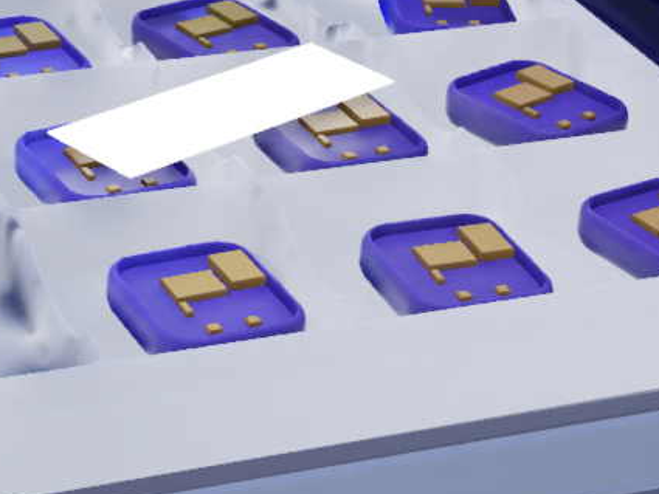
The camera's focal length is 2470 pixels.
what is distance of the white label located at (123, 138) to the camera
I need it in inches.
22.4 in or so.
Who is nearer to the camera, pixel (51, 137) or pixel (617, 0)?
Pixel (51, 137).
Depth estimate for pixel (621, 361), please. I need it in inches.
Looks like 20.6 in.
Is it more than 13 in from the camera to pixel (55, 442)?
Yes.
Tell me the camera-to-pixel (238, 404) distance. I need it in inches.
Close to 19.3 in.
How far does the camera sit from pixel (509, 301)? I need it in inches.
It's roughly 20.2 in from the lens.
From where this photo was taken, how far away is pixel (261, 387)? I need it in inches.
I'd say 19.3 in.
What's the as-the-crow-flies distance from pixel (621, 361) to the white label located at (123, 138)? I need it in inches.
5.0 in
